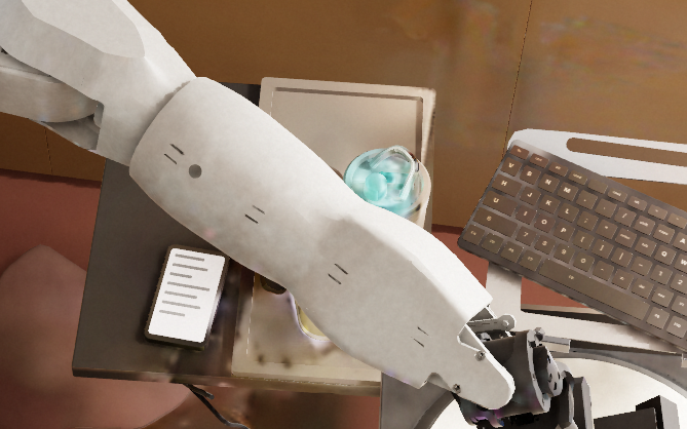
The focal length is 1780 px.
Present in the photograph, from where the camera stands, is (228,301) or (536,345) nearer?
(536,345)

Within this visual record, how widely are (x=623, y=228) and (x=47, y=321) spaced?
1276mm

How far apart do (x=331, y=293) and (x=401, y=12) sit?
3.838ft

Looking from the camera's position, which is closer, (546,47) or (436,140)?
(546,47)

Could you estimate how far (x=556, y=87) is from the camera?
2.495 meters

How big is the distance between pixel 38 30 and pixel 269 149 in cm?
19.3

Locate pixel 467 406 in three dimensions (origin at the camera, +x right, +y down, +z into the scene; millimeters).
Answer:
(90, 139, 1286)

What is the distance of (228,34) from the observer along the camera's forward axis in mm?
2492

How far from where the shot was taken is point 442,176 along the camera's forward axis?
2697 millimetres

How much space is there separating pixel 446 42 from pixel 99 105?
116.5 centimetres

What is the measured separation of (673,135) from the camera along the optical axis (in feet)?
8.363

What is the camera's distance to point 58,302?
2.667 meters

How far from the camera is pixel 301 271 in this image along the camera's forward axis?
129.9cm

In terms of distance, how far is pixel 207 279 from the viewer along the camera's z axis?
2.050 metres

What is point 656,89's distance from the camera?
2.471 m

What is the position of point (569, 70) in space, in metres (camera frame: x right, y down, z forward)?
(0.313, -0.200, 2.461)

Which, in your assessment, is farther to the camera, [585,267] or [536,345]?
[585,267]
